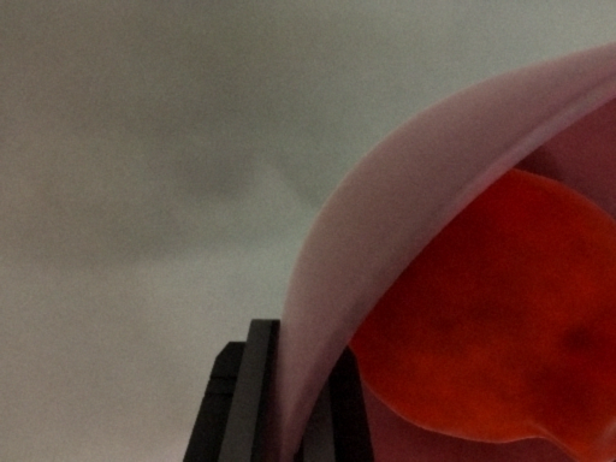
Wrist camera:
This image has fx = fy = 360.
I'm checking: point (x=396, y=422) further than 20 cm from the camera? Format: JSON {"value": false}
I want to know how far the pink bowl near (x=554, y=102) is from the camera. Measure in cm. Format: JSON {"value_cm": 4.3}
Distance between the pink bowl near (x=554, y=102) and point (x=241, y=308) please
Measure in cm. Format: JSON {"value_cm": 21.2}
